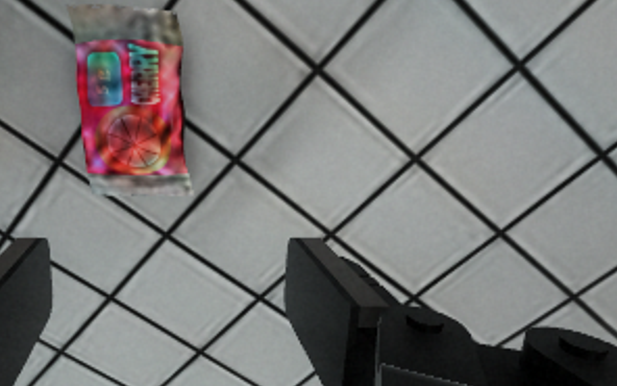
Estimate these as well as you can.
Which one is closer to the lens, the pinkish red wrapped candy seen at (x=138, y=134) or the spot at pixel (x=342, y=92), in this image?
pinkish red wrapped candy seen at (x=138, y=134)
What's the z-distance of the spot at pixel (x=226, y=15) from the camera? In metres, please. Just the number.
0.123
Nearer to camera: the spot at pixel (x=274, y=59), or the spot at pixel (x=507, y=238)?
spot at pixel (x=274, y=59)
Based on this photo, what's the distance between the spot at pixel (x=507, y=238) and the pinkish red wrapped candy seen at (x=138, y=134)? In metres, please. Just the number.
0.140
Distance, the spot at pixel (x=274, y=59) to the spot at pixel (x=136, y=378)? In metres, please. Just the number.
0.148
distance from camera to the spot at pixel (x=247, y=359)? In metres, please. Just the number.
0.187
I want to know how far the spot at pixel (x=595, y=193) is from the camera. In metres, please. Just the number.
0.188
